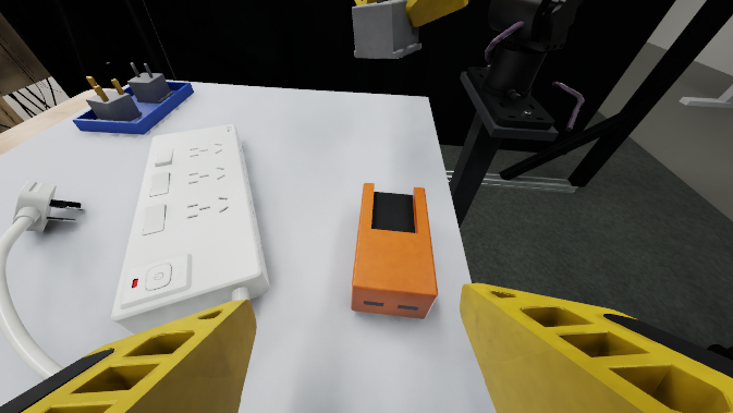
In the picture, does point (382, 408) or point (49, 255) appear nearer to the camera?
point (382, 408)

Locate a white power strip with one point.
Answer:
(174, 271)

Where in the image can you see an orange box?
(407, 248)

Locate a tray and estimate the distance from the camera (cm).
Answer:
(182, 90), 38.3 cm

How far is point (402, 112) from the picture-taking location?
0.400m

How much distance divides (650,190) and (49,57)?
8.542ft

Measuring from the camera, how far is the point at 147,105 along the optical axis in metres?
0.367

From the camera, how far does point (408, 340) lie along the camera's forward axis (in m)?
0.174

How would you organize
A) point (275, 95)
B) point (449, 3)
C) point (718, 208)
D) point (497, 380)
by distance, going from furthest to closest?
point (718, 208)
point (275, 95)
point (449, 3)
point (497, 380)

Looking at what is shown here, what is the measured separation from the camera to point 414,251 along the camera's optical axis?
0.179 meters

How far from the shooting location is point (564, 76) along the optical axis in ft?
3.965

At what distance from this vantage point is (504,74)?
37.9 centimetres

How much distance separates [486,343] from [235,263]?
15.6 cm

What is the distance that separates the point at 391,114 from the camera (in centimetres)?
39.4

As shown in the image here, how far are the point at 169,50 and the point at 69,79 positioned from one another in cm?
38.9

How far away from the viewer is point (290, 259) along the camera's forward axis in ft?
0.685

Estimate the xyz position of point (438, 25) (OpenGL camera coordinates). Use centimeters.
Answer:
(28.5, 73.7, -110.4)

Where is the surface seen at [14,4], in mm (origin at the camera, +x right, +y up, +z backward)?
(-1188, 677, -821)

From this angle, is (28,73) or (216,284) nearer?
(216,284)

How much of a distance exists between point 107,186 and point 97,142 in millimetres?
102
